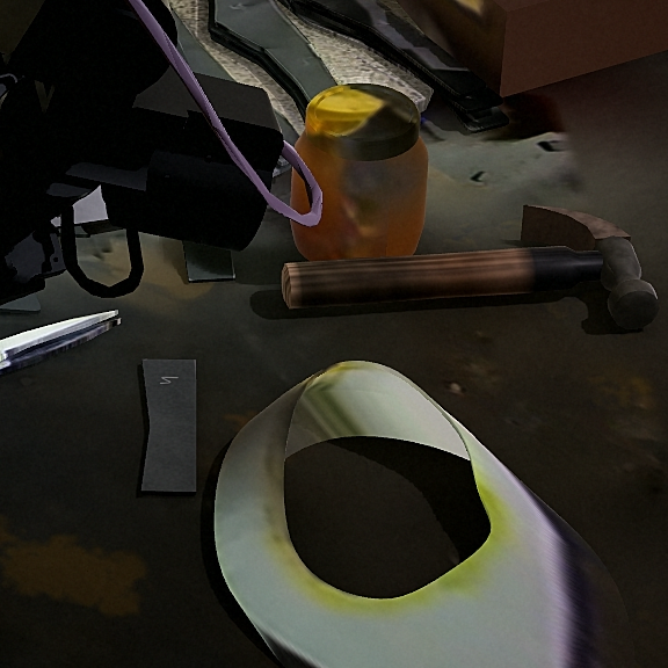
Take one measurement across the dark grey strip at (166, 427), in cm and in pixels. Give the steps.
Actual size ≈ 2.4 cm
Edges: (149, 427), (195, 427)
Size in pixels = 195 - 149 = 46 px
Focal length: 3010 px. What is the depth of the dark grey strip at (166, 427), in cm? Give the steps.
Depth = focal length × actual size / size in pixels = 3010 × 2.4 / 46 = 157.0 cm
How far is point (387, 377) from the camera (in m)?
1.551
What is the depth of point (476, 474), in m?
1.502
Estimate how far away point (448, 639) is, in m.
1.423
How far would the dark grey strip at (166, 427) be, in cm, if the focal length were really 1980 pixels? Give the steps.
Depth = focal length × actual size / size in pixels = 1980 × 2.4 / 46 = 103.3 cm
